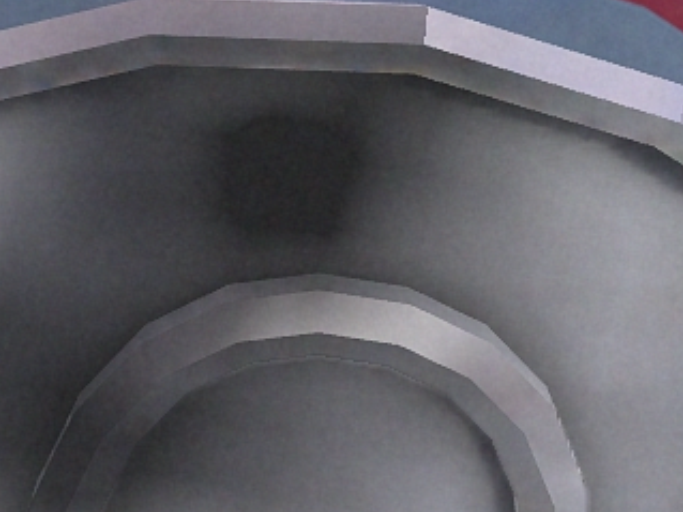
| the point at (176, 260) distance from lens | 45 millimeters |
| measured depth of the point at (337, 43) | 38 millimeters |
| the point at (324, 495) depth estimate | 48 millimeters |
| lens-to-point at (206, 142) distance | 43 millimeters |
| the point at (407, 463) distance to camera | 47 millimeters |
